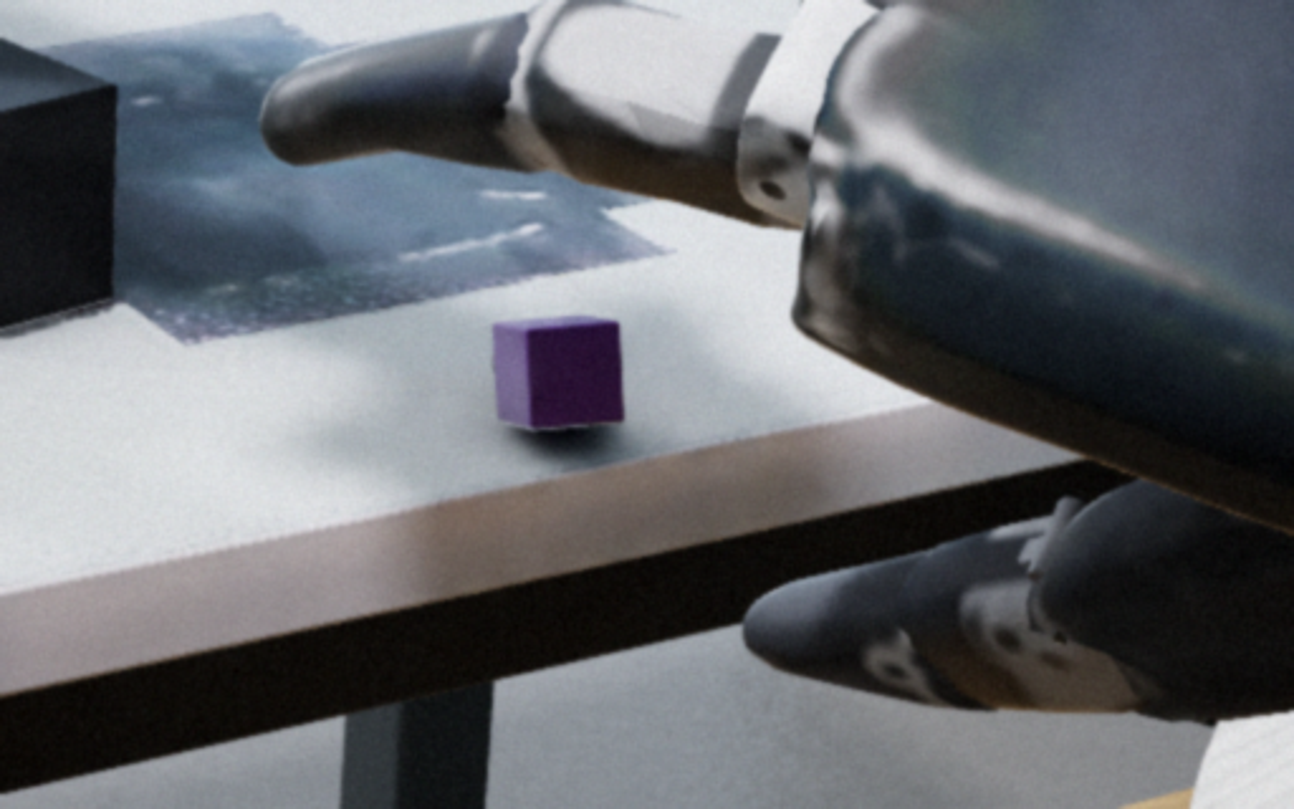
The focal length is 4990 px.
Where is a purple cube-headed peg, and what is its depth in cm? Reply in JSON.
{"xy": [542, 380], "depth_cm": 82.0}
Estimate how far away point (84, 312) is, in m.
0.873
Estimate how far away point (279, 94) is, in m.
0.540
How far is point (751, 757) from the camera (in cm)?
245.4
